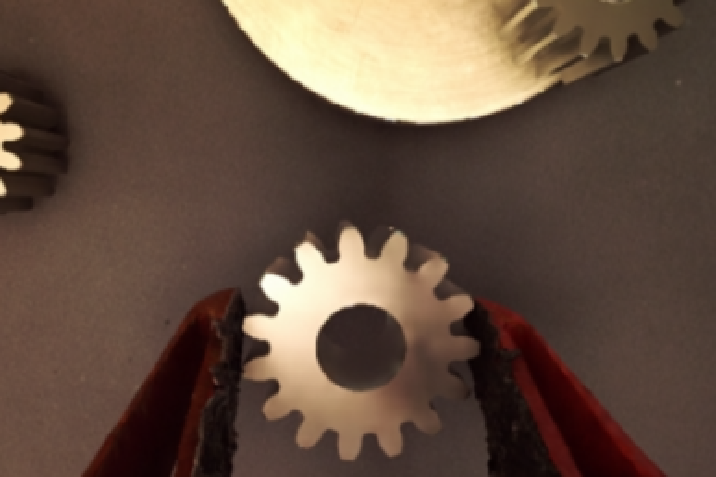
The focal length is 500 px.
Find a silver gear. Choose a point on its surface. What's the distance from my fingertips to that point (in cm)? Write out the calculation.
Where the fingertips would meet: at (356, 321), depth ≈ 10.3 cm
Silver gear: at (320, 366), depth ≈ 8.8 cm
Ahead = object depth − fingertip depth = 8.8 − 10.3 = -1.5 cm
Right of the fingertips ≈ -0.7 cm
Down from the fingertips ≈ 0.6 cm
Distance = √(ahead² + right² + down²) = √((-1.5)² + (-0.7)² + 0.6²) = 1.8 cm
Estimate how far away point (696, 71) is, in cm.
15.7
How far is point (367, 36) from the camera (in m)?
0.145
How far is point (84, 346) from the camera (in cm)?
16.3
